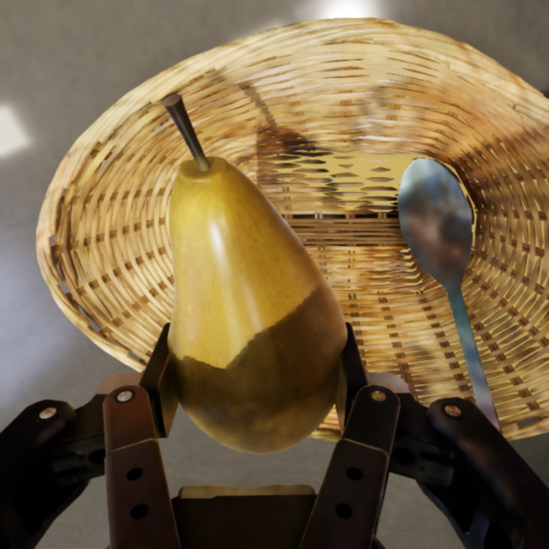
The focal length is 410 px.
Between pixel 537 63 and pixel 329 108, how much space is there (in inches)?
3.29

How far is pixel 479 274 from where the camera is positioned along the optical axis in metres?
0.191

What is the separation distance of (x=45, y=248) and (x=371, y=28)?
0.138 meters

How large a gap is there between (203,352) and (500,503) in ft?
0.263

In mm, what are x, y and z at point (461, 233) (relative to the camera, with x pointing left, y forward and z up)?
(-78, 172, 17)

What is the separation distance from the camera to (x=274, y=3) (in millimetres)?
170

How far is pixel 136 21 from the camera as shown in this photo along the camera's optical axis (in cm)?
18.4

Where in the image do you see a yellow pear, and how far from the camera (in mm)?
(246, 267), 109 mm

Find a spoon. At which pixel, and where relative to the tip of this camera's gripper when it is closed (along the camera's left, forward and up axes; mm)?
(427, 211), offset (-73, 19, 52)

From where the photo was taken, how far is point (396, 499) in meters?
0.304

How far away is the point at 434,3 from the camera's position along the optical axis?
0.159 metres

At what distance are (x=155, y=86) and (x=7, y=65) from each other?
0.425 ft

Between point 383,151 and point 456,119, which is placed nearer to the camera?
point 456,119

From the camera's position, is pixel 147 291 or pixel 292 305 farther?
pixel 147 291

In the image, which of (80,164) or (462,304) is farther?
(462,304)

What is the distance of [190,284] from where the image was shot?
0.114m

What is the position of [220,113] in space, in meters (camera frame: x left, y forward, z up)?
(0.021, 0.159, 0.062)

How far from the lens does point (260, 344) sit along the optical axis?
11.7cm

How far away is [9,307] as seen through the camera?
291 mm
